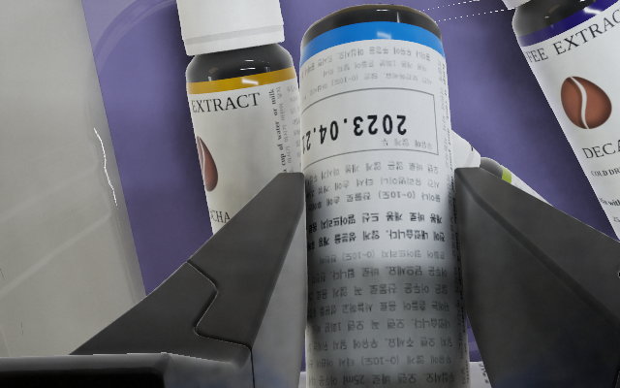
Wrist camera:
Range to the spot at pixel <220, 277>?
Approx. 0.073 m.
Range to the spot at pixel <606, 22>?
Approx. 0.140 m.
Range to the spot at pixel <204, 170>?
Approx. 0.152 m.
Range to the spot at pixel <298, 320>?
Approx. 0.093 m.
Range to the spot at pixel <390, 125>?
Approx. 0.101 m.
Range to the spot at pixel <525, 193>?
Approx. 0.096 m.
